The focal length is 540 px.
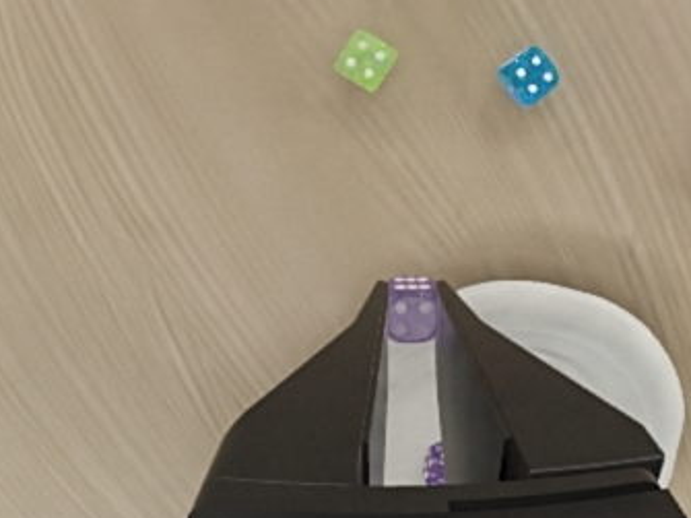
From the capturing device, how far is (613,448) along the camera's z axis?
0.207 ft

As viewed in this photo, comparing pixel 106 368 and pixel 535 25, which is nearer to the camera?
pixel 535 25

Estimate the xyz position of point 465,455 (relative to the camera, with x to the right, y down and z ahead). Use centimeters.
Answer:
(2.2, 3.7, 9.5)

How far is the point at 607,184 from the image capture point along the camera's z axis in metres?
0.16

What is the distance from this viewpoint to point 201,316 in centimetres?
18.4

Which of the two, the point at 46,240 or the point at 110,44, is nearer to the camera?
the point at 110,44

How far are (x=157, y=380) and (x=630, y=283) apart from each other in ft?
0.58

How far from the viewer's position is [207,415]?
0.639 feet

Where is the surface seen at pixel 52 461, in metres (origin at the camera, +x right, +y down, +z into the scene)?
(-0.134, 0.093, 0.209)

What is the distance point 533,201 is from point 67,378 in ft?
0.62

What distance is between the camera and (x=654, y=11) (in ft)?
0.48

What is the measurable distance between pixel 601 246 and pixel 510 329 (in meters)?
0.04

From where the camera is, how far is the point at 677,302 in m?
0.17

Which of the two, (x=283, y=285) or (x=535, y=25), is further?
(x=283, y=285)

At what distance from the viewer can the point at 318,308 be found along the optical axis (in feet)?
0.59

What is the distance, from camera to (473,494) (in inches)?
2.29

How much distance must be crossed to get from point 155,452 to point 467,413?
6.15 inches
